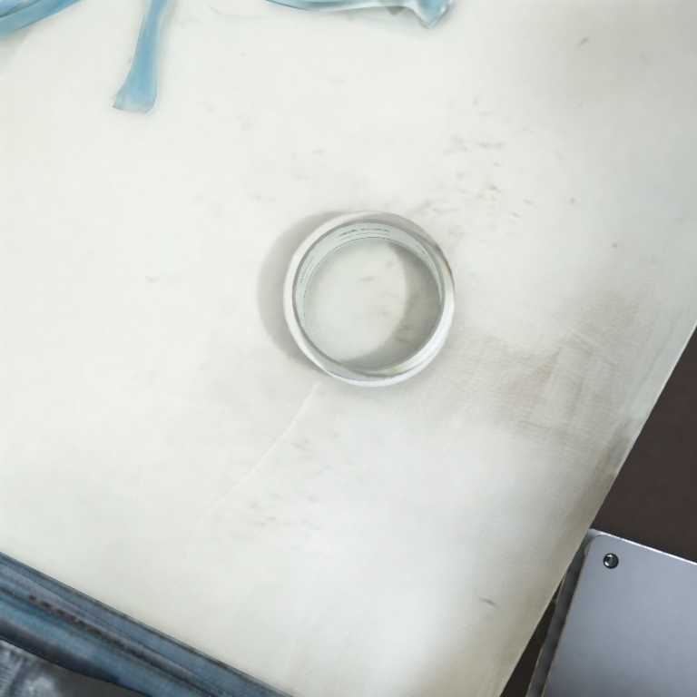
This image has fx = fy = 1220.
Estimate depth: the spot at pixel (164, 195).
69.7 centimetres
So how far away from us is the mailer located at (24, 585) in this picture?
67.8 centimetres
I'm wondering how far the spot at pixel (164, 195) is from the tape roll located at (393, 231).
13.9 centimetres
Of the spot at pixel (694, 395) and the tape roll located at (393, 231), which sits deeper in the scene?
The spot at pixel (694, 395)
